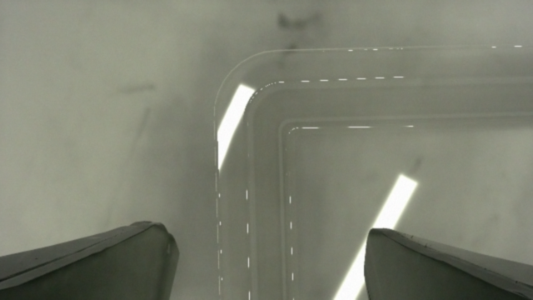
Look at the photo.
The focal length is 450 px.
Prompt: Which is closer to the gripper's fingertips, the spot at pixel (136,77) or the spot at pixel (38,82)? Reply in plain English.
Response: Out of the spot at pixel (136,77) and the spot at pixel (38,82), the TCP is closer to the spot at pixel (136,77).

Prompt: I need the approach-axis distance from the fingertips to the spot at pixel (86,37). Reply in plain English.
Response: The fingertips would come level with the spot at pixel (86,37) after a forward move of 61 mm.

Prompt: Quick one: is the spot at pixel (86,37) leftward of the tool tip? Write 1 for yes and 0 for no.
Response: 1

